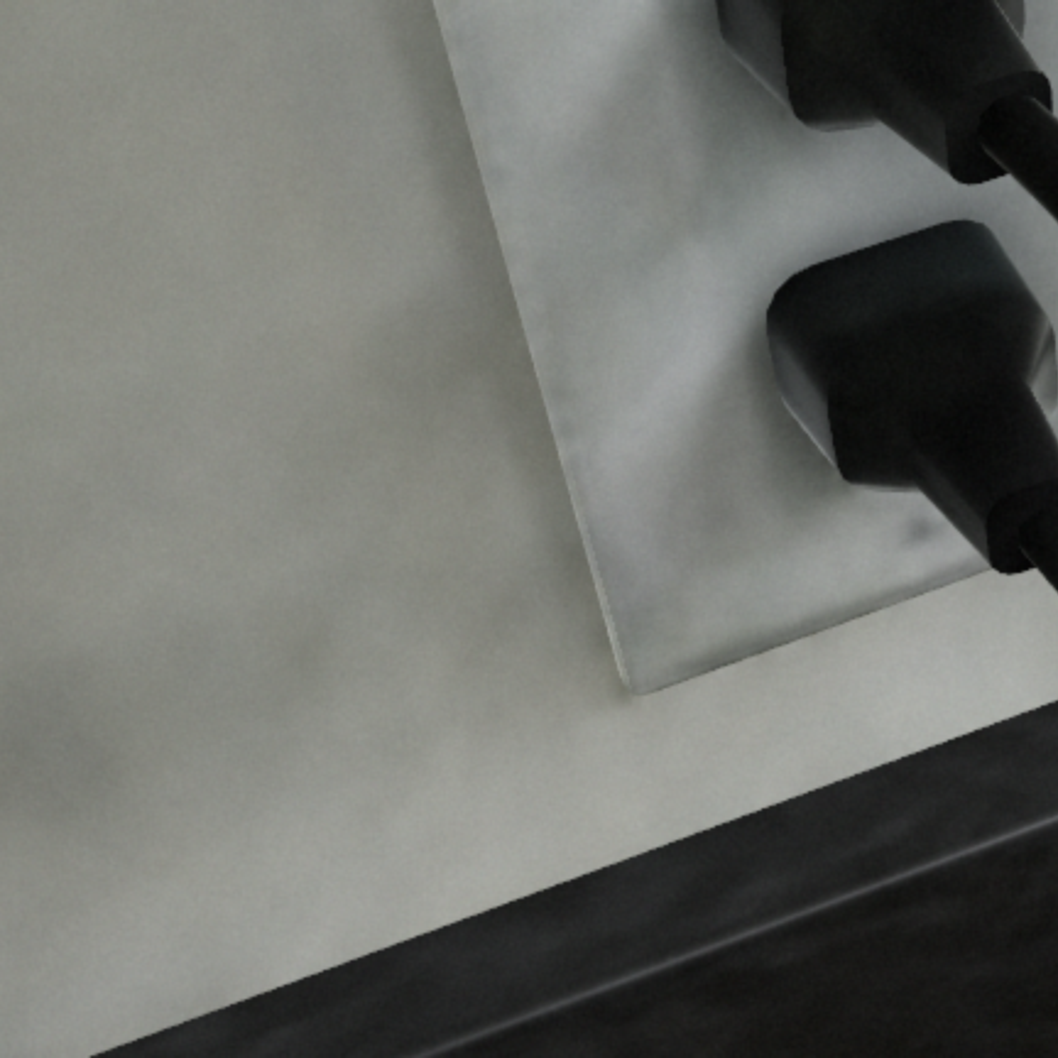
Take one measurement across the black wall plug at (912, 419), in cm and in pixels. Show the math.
True size ≈ 2.6 cm
Edge pixels: (822, 450), (1057, 372)
Apparent size = √((1057 − 822)² + (450 − 372)²) = 248 px
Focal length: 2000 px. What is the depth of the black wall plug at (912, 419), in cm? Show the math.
Distance = focal length × true size ÷ apparent size = 2000 × 2.6 ÷ 248 = 21.0 cm
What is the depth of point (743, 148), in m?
0.202
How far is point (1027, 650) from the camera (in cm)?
26.4
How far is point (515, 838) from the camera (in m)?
0.258
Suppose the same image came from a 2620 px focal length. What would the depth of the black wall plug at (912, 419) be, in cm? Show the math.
Distance = focal length × true size ÷ apparent size = 2620 × 2.6 ÷ 248 = 27.5 cm
